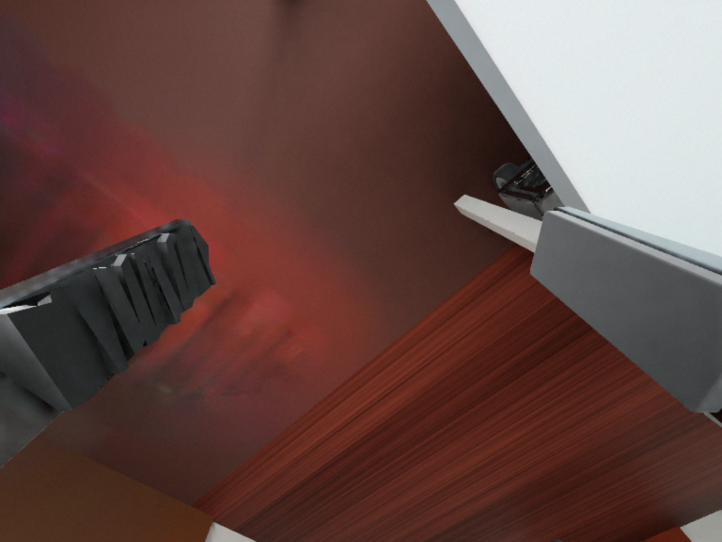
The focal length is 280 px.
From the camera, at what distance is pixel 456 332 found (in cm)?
111.3

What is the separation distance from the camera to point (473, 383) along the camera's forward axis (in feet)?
3.990

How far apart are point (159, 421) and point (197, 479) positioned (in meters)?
0.417

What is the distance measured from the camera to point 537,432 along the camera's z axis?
1344 millimetres

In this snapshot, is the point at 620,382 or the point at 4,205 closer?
the point at 4,205

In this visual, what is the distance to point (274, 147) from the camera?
84.1 centimetres

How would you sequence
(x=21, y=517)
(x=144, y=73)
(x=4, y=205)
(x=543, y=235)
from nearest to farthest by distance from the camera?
(x=543, y=235) → (x=144, y=73) → (x=4, y=205) → (x=21, y=517)

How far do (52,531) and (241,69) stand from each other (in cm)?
186.2

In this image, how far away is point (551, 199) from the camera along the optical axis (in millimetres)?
517

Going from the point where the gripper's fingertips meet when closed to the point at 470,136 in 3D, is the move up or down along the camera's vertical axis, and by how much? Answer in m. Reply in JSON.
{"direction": "up", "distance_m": 0.397}

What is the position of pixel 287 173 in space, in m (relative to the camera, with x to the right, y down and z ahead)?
(-0.229, -0.302, 0.871)

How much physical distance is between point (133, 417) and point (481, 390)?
1.545 m

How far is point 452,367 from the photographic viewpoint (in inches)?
46.44

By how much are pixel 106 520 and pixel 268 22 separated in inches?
79.87

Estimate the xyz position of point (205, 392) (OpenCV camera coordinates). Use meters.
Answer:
(-0.664, 0.520, 1.197)

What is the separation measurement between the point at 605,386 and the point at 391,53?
5.136 ft

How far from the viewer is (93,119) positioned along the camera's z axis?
802 millimetres

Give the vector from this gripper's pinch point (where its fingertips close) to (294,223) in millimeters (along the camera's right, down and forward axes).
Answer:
(-222, -151, 849)

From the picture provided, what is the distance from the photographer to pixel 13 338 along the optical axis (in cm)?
3.9

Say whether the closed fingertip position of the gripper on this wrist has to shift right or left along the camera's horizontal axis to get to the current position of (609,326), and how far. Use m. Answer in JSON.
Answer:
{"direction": "right", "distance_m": 0.047}

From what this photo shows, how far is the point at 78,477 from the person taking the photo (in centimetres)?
126.7

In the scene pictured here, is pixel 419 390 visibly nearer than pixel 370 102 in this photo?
No

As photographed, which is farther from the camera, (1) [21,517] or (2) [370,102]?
(1) [21,517]

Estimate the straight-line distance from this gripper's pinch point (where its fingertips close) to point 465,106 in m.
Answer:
0.921

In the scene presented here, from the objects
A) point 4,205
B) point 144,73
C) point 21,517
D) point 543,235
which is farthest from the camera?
point 21,517

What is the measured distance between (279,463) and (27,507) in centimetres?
96.2

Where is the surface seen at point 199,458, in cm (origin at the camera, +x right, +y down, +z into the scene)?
(-77.8, 90.5, 135.2)
